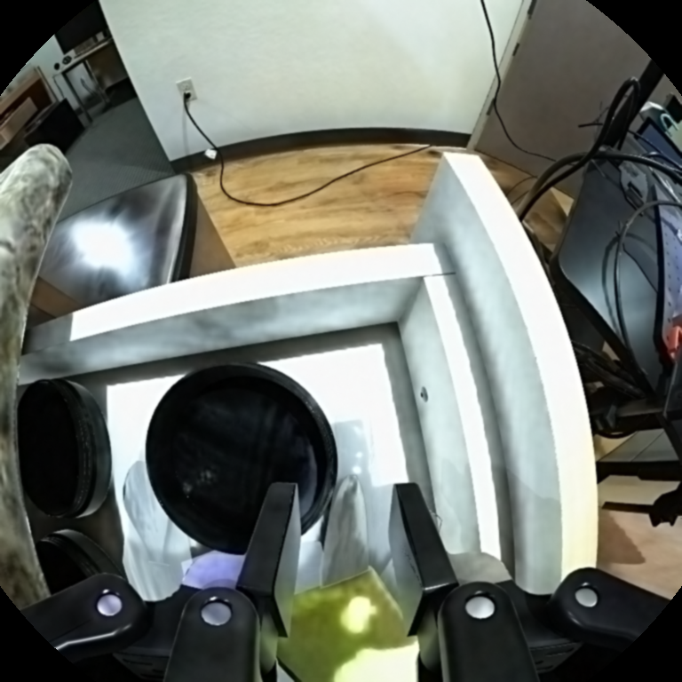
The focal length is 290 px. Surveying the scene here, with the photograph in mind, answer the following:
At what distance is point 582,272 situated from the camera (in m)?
0.172

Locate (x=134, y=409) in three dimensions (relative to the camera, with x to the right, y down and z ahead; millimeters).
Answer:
(-127, 42, 143)

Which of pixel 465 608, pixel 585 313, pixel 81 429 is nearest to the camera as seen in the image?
pixel 465 608

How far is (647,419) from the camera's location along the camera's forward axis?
18.5cm

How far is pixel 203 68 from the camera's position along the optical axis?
67.2 centimetres

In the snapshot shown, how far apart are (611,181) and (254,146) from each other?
4.579 ft

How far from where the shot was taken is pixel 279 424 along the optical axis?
0.142 meters

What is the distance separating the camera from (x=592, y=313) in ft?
0.548

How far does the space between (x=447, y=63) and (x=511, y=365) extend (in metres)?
1.435

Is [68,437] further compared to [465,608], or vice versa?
[68,437]

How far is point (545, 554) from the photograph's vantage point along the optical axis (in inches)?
2.49

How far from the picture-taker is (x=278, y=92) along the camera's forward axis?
87.7 centimetres

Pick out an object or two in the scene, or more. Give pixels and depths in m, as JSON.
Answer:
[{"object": "cord", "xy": [630, 218], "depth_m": 0.156}, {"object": "black lid", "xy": [77, 427], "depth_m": 0.112}]

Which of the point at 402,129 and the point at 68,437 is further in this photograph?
the point at 402,129

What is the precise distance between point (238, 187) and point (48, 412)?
49.53 inches

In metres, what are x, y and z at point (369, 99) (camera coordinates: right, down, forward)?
(0.128, -1.075, 0.967)

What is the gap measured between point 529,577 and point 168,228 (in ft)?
1.363

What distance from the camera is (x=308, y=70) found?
796 mm
